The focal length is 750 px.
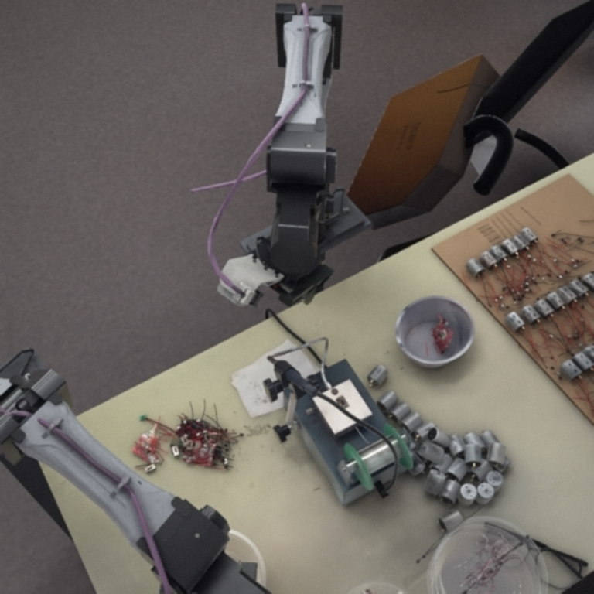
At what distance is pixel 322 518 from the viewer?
1.094 meters

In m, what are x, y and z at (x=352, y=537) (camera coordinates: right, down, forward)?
(0.080, 0.347, 1.079)

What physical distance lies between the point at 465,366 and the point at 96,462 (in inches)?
26.35

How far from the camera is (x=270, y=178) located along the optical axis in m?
0.935

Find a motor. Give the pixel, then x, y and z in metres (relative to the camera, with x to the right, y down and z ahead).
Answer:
[542,307], at (0.413, 0.018, 1.261)

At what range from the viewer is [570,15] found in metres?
1.926

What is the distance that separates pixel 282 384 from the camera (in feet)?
3.297

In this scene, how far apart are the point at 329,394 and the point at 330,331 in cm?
19.0

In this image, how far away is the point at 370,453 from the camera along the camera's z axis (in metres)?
1.014

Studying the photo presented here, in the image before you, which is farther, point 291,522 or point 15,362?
point 15,362

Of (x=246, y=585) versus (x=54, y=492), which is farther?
(x=54, y=492)

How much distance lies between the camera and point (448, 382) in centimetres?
121.6

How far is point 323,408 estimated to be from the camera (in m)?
1.088

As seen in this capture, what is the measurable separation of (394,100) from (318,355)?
71.9cm

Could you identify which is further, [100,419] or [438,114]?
[438,114]

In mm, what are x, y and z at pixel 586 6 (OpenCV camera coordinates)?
(751, -753, 1944)

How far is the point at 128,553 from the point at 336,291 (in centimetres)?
54.5

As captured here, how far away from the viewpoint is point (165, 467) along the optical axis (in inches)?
44.82
